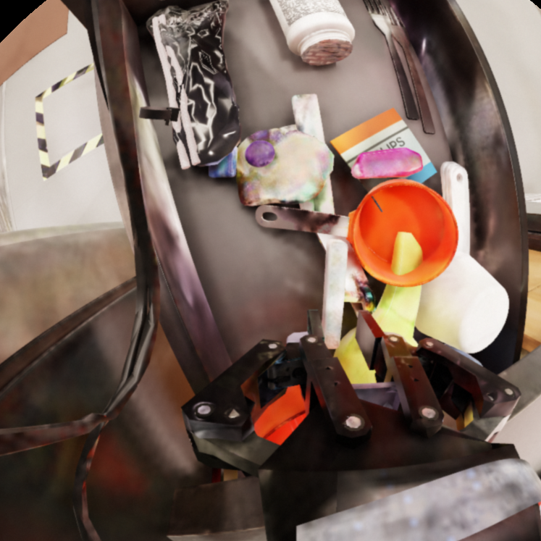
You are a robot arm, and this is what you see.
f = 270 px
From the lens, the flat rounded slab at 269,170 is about 18.0 centimetres away.
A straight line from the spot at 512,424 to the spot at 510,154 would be 19.3 centimetres long.
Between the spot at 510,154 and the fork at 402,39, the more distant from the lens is the fork at 402,39.
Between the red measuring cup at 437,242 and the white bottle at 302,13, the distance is 20.3 centimetres.
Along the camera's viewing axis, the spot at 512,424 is 9.7 centimetres out.
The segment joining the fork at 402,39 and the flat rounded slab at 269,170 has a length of 20.7 centimetres.
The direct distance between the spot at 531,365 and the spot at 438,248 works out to 12.1 centimetres.
